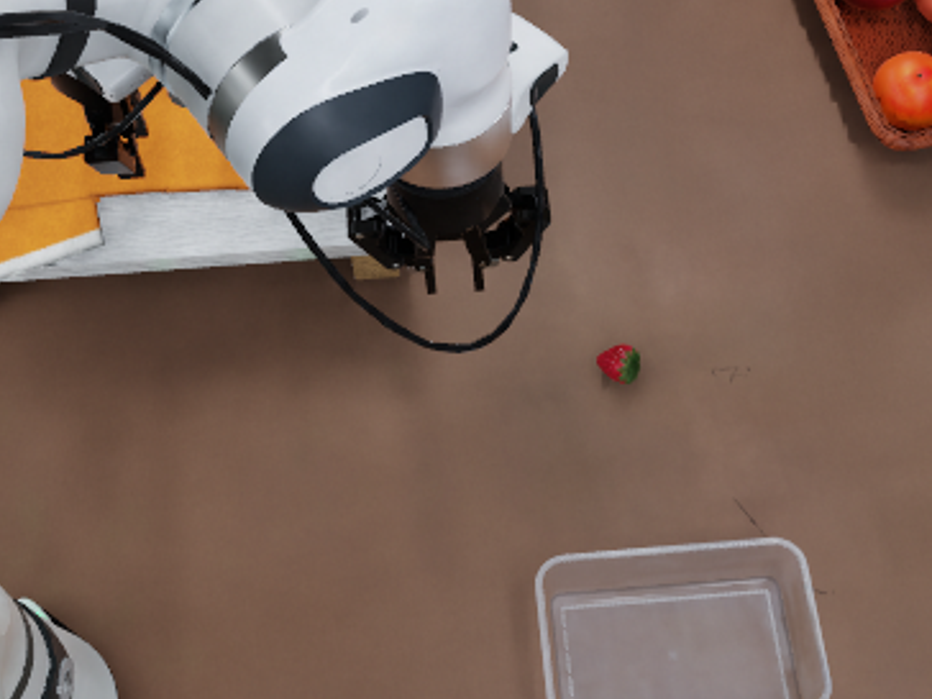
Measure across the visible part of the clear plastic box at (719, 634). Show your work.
Real size ≈ 20.6 cm
Opposite edges: (542, 649), (819, 626)
Size in pixels = √((819 − 542)² + (649 − 626)²) = 278 px
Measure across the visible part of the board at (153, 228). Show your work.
Real size ≈ 7.1 cm
Opposite edges: (151, 192), (157, 271)
Size in pixels = √((157 − 151)² + (271 − 192)²) = 79 px
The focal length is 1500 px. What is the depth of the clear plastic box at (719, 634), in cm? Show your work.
Distance from the camera = focal length × real size / size in pixels = 1500 × 20.6 / 278 = 111.2 cm
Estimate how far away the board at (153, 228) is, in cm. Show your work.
Distance from the camera = focal length × real size / size in pixels = 1500 × 7.1 / 79 = 134.8 cm
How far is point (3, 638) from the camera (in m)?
0.897
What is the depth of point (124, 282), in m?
1.367
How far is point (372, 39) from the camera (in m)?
0.758
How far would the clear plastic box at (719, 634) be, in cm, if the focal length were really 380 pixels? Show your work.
Distance from the camera = focal length × real size / size in pixels = 380 × 20.6 / 278 = 28.2 cm
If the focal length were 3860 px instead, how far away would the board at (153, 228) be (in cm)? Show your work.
Distance from the camera = focal length × real size / size in pixels = 3860 × 7.1 / 79 = 346.9 cm
